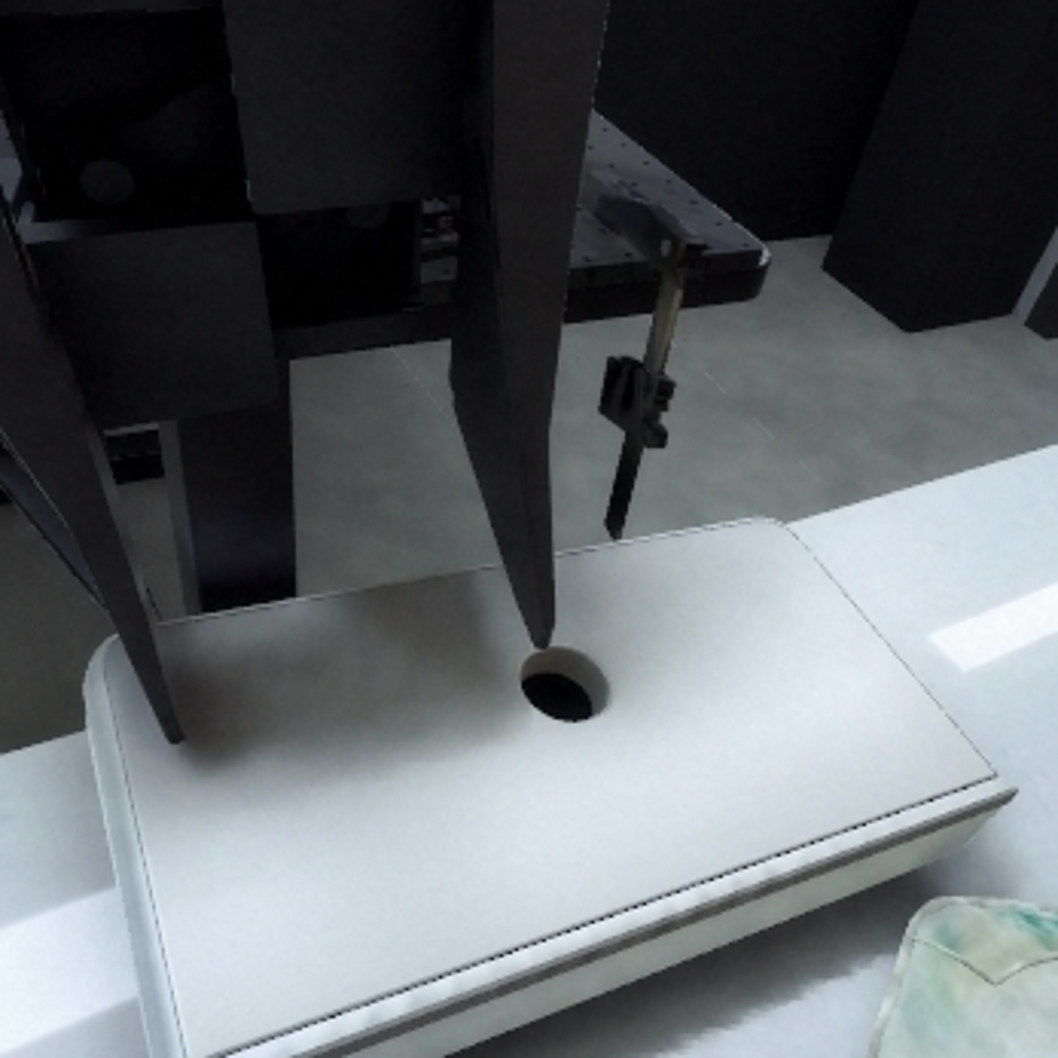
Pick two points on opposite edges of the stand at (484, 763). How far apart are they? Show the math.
Actual span ≈ 17.7 cm
Edge pixels: (122, 908), (865, 613)
Apparent span = √((865 - 122)² + (908 - 613)²) = 799 px
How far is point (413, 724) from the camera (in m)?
0.201
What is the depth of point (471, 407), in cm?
22.0
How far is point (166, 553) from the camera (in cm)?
142.9
